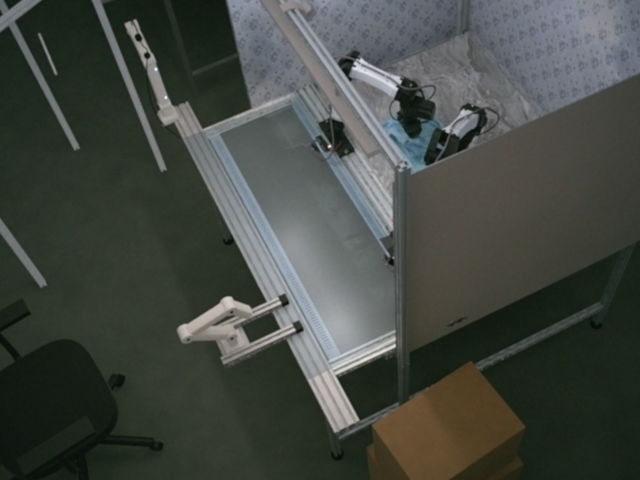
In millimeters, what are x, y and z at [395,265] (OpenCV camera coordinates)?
(213, 71, 2300)

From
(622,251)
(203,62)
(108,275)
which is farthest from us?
(203,62)

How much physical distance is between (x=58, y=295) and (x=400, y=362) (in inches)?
75.21

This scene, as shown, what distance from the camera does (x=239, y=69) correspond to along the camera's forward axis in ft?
15.247

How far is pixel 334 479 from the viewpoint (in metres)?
3.303

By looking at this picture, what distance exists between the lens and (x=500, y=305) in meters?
2.862

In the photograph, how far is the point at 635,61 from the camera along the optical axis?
8.543 ft

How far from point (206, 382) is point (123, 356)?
0.416m

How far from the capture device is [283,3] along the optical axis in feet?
7.358

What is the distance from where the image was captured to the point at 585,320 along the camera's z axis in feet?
11.790

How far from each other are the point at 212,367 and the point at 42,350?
0.756 m

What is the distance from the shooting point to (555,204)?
2450 millimetres

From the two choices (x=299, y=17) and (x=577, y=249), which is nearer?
(x=299, y=17)

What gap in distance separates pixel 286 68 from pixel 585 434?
75.84 inches

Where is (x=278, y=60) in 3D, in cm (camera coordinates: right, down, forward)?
(-16.6, -71.7, 326.3)

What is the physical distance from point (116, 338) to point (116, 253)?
0.473 m

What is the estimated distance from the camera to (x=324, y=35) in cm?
327.1

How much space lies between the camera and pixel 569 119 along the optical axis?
2.121 metres

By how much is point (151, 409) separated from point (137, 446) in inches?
6.69

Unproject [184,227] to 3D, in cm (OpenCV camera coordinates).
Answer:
(-67.3, -6.3, 406.7)

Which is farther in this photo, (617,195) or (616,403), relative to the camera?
(616,403)

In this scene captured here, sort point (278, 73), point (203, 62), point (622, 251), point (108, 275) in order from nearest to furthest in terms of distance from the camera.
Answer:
point (622, 251) → point (278, 73) → point (108, 275) → point (203, 62)

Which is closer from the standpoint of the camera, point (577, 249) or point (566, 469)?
point (577, 249)
